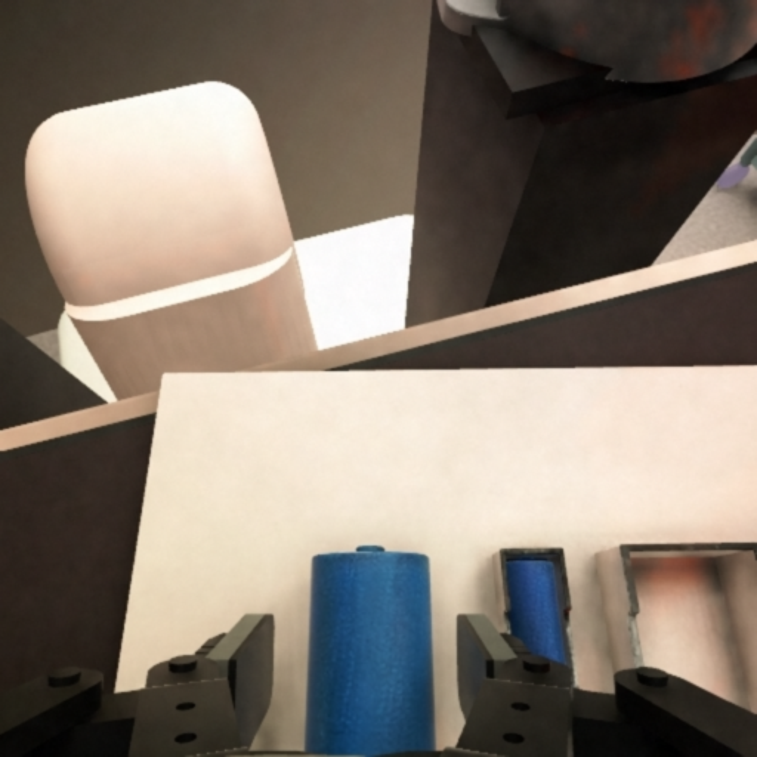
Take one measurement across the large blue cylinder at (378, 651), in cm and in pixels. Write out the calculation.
True span ≈ 3.2 cm
Endpoints: (307, 651), (433, 651)
Span in pixels = 433 - 307 = 126 px
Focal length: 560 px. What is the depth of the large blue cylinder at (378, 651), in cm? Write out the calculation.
Depth = focal length × true span / span in pixels = 560 × 3.2 / 126 = 14.2 cm
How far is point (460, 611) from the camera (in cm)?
16.6
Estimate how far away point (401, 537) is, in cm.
17.4
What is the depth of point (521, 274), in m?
0.372
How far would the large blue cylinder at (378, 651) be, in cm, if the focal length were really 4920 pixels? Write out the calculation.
Depth = focal length × true span / span in pixels = 4920 × 3.2 / 126 = 125.0 cm
